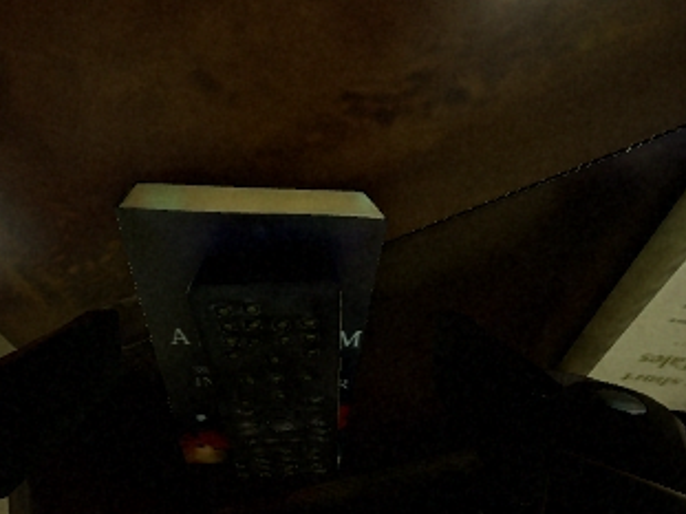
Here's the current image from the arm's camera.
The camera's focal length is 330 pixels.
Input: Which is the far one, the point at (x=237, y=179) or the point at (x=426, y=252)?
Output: The point at (x=426, y=252)
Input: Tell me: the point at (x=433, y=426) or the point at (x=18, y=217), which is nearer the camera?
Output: The point at (x=18, y=217)
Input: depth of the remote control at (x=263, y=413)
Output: 6.0 inches
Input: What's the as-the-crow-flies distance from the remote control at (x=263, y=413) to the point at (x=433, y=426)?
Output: 6.7 inches
